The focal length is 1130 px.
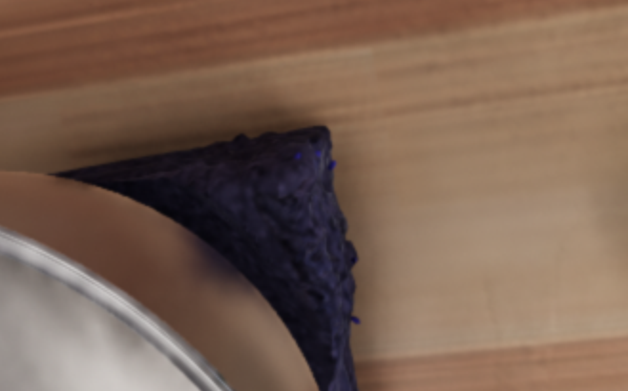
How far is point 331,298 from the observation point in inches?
7.46

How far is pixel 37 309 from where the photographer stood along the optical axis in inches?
7.48

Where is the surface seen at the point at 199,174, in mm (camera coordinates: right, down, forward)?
(-18, -3, 184)

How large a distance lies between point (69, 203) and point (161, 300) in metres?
0.024

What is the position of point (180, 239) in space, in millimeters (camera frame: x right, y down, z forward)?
(-19, 6, 163)

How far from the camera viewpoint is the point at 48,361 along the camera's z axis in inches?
7.59

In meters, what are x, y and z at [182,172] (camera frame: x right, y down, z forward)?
(-0.021, -0.004, 0.187)

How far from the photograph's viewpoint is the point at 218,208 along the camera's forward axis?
0.603 ft

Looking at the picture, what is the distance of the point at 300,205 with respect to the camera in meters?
0.178

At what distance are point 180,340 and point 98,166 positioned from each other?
85 millimetres

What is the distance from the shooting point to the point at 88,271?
5.06 inches

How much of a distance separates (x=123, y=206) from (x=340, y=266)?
4.5cm

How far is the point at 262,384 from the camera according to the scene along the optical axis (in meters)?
0.146

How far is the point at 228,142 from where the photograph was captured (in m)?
0.202

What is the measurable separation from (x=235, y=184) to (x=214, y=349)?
0.146 feet

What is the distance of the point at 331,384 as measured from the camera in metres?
0.197
